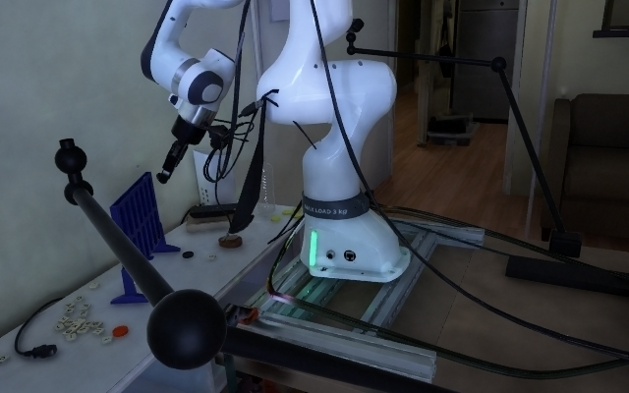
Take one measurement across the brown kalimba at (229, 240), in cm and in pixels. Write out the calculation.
Real size ~ 7.3 cm
Opposite edges: (218, 240), (242, 240)
Size in pixels = 242 - 218 = 24 px
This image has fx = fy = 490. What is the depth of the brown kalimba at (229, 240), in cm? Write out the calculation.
Distance from the camera = focal length * real size / size in pixels = 490 * 7.3 / 24 = 149.0 cm
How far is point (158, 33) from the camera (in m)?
1.06
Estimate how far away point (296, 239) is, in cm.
166.3
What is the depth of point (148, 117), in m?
1.47
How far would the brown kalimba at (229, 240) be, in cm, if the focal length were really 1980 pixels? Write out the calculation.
Distance from the camera = focal length * real size / size in pixels = 1980 * 7.3 / 24 = 602.2 cm
